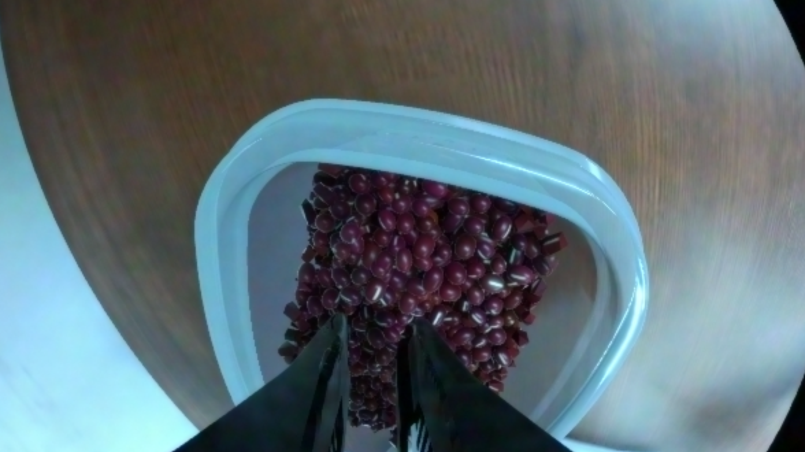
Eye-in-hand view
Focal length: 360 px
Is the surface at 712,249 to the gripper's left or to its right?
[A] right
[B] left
A

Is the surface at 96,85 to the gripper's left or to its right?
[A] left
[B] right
A

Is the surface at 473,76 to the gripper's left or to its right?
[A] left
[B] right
B

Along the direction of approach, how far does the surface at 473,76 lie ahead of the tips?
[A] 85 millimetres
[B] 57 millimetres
B

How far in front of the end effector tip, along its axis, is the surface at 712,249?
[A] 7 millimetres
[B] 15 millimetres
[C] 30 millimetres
C

